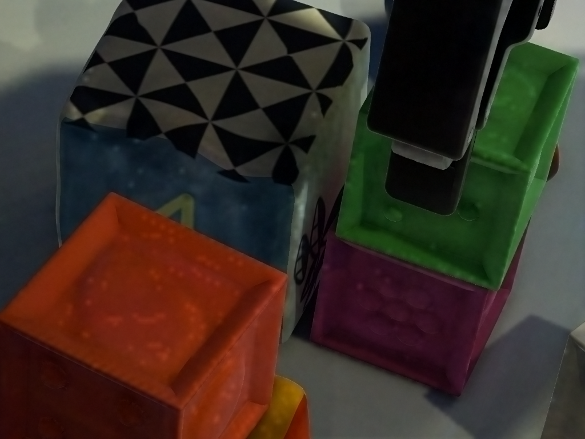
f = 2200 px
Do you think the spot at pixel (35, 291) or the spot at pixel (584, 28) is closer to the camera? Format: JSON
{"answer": "spot at pixel (35, 291)"}
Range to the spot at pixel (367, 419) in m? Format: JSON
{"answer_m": 0.702}
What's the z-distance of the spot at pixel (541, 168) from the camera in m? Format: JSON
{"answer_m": 0.698}
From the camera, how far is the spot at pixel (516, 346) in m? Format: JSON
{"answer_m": 0.730}
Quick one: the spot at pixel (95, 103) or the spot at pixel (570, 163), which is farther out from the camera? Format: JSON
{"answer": "spot at pixel (570, 163)"}
